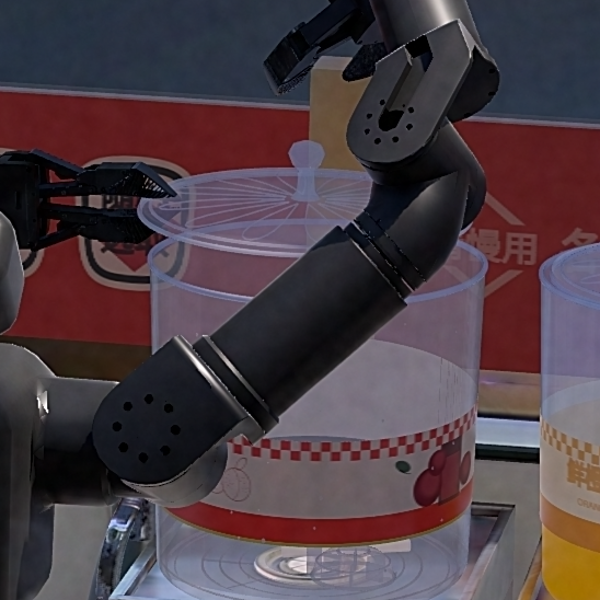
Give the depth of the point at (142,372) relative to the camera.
approx. 11.0 feet
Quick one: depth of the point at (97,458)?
approx. 11.1 feet
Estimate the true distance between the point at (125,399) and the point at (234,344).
approx. 0.3 feet
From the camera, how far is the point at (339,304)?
approx. 11.1 feet
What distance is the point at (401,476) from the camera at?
approx. 12.4 feet
